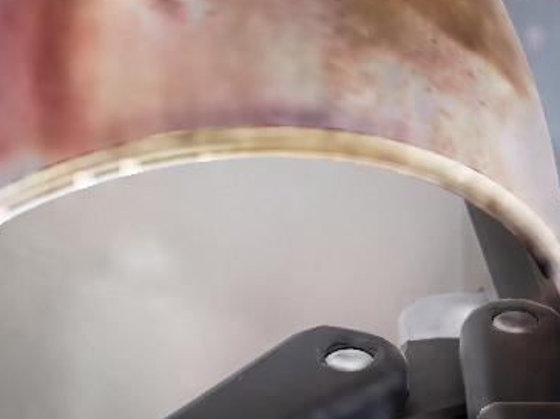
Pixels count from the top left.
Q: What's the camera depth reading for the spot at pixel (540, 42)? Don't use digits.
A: twenty-four centimetres
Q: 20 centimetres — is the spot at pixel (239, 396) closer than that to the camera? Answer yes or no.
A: yes
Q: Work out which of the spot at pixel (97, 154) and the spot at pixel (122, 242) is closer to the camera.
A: the spot at pixel (97, 154)
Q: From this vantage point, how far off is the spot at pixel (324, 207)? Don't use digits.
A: twenty-two centimetres
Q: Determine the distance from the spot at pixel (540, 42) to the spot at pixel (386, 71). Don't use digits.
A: twelve centimetres
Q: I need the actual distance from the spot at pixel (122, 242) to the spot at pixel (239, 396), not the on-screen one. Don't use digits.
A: eleven centimetres
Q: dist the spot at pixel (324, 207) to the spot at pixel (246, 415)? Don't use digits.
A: eleven centimetres
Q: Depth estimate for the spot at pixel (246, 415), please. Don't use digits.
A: eleven centimetres
